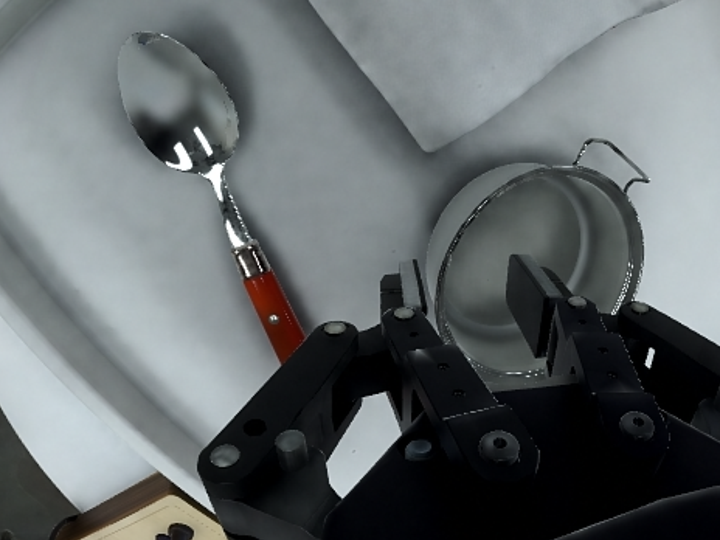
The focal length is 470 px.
Operator: Determine the distance from point (173, 335) to the red-handled utensil at (193, 140).
Robot: 0.09 metres.
Operator: Determine the distance from point (509, 55) to point (398, 98).
Robot: 0.05 metres.
Operator: Determine the distance from point (384, 51) to point (14, 3).
Robot: 0.15 metres.
Operator: Determine the distance from point (247, 157) to point (408, 219).
Robot: 0.07 metres.
Operator: Depth ordering question: the red-handled utensil at (193, 140) in front of point (408, 219) relative to the camera?
Robot: Yes.
Operator: Work out how far point (173, 335) is from the camera's viewpoint.
Robot: 0.21 metres.
Operator: Point (509, 55) and point (247, 157): which one is nearer to the camera?
Robot: Point (509, 55).
